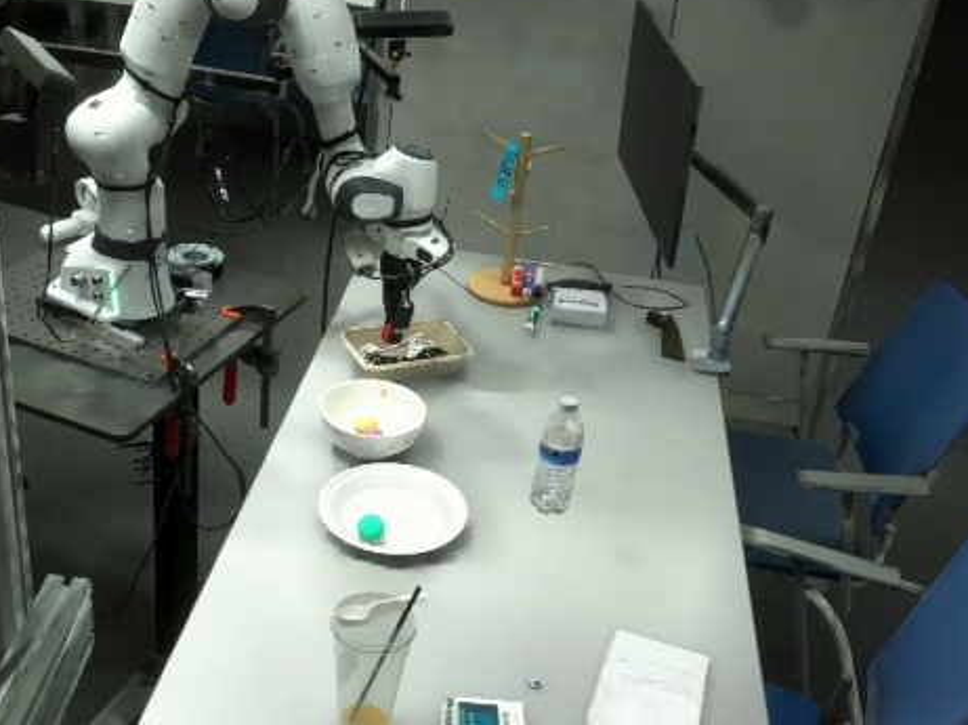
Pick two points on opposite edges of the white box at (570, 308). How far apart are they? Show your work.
Physical span ≈ 11.1 cm
Opposite edges: (552, 308), (606, 308)
Span in pixels = 606 − 552 = 54 px
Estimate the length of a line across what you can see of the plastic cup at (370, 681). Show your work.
Physical span ≈ 7.4 cm
Opposite edges: (336, 681), (400, 681)
Span in pixels = 400 − 336 = 64 px
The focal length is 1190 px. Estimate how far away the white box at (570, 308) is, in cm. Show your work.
Distance from the camera = focal length × physical span ÷ span in pixels = 1190 × 11.1 ÷ 54 = 244.6 cm
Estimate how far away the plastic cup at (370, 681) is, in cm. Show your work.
Distance from the camera = focal length × physical span ÷ span in pixels = 1190 × 7.4 ÷ 64 = 137.6 cm
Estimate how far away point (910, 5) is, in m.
2.843
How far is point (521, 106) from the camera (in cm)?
309.9
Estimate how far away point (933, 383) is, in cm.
235.7
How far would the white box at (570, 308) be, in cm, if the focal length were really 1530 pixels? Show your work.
Distance from the camera = focal length × physical span ÷ span in pixels = 1530 × 11.1 ÷ 54 = 314.5 cm
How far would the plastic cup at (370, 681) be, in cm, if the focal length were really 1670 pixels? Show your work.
Distance from the camera = focal length × physical span ÷ span in pixels = 1670 × 7.4 ÷ 64 = 193.1 cm
